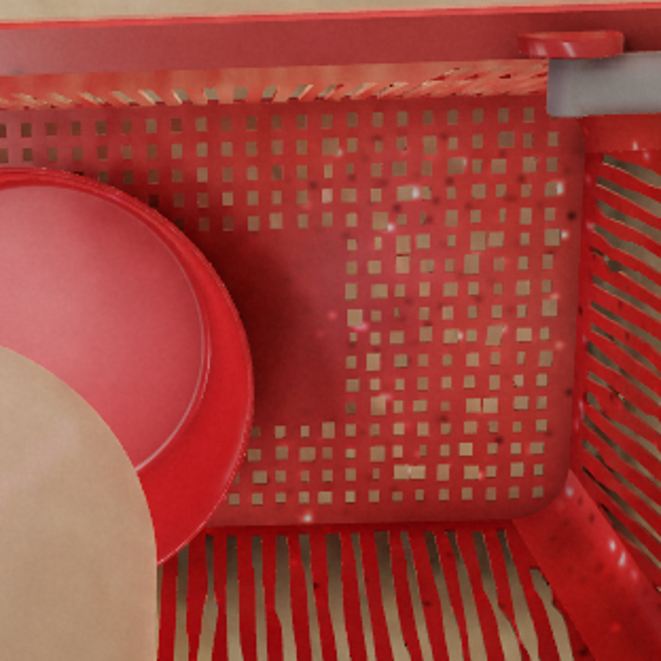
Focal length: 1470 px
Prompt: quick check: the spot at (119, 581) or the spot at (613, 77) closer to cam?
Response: The spot at (119, 581).

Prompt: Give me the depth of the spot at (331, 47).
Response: 25.9 centimetres.

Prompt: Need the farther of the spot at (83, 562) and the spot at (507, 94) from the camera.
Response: The spot at (507, 94).

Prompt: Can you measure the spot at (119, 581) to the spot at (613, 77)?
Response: 12.7 centimetres.

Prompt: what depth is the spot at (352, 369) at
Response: 42.7 centimetres.

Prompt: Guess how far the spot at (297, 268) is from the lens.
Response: 41.7 centimetres.

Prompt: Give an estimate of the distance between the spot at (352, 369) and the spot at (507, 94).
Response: 8.9 centimetres.

